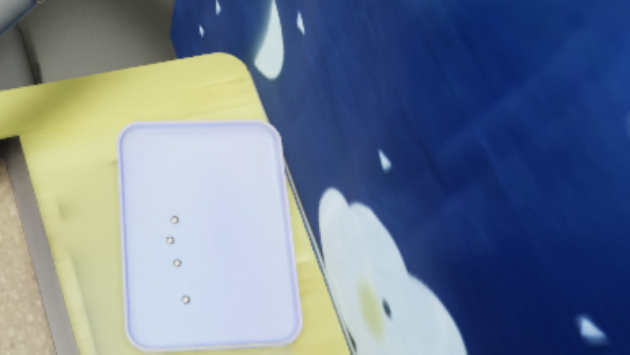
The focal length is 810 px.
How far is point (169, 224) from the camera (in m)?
1.034
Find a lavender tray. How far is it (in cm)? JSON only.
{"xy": [254, 285], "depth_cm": 102.1}
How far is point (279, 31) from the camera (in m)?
1.000
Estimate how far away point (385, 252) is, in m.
0.846
